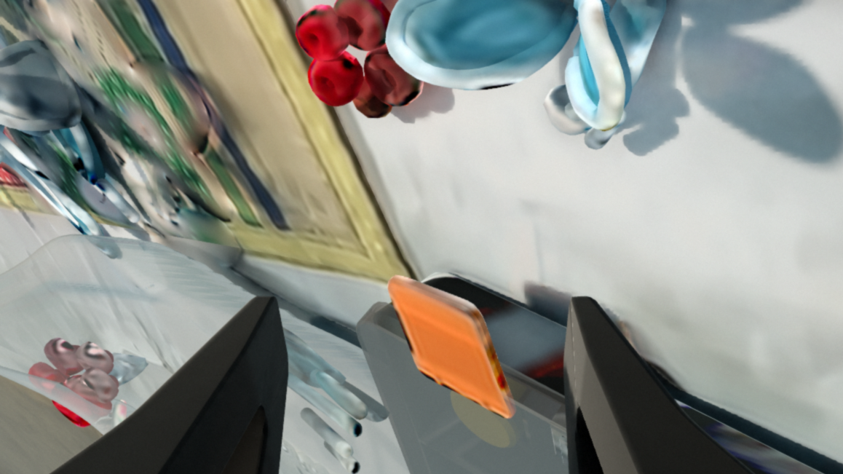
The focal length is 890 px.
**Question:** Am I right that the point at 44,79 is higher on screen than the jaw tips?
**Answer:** Yes.

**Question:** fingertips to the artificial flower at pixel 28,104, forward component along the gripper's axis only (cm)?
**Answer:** Approximately 27.8 cm.

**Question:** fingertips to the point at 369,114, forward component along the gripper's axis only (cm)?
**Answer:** Approximately 16.7 cm.

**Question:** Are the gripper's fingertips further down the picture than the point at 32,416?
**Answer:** No.

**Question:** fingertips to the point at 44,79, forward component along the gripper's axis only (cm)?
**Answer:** Approximately 28.7 cm.

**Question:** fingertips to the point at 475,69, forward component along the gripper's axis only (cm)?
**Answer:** Approximately 10.5 cm.

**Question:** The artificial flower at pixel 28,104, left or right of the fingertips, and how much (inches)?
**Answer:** 7.9 in to the left, more or less.

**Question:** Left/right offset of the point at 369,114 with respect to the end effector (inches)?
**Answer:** About 1.0 in to the left, I think.

